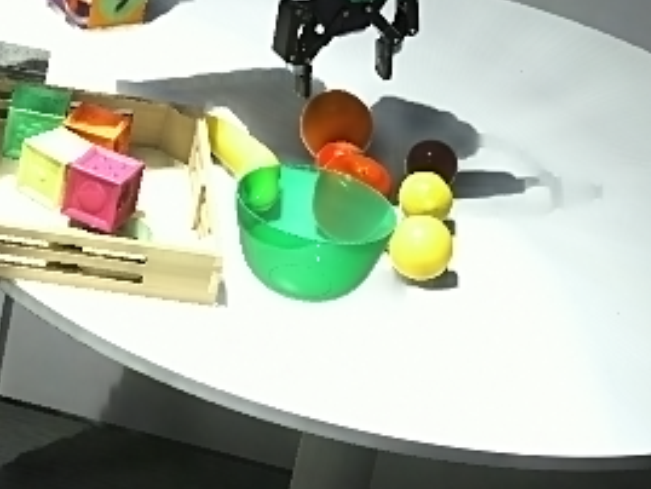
Input: Depth to the orange fruit at (354, 114), please. Measure in metres. Number only.
Output: 4.02
Input: What's the 3D distance the orange fruit at (354, 114) to the green bowl at (289, 219)? Measure in metres. Number only.
Output: 0.20
Input: Can you tell how far pixel (228, 453) is from the camera? Measure in metres. Number only.
Output: 4.94
Input: Guess how far the green bowl at (289, 219) is from the lens. Measure in metres. Number only.
Output: 3.85
Input: Measure the straight-line distance from pixel (342, 417) to the yellow fruit at (422, 248). Measure in metres. Number only.
Output: 0.27
Input: Measure how far pixel (330, 95) and pixel (618, 93) are from each other. Measure in metres. Number only.
Output: 0.43
Input: In this image, which is closer: pixel (342, 417) or pixel (20, 374)?
Output: pixel (342, 417)
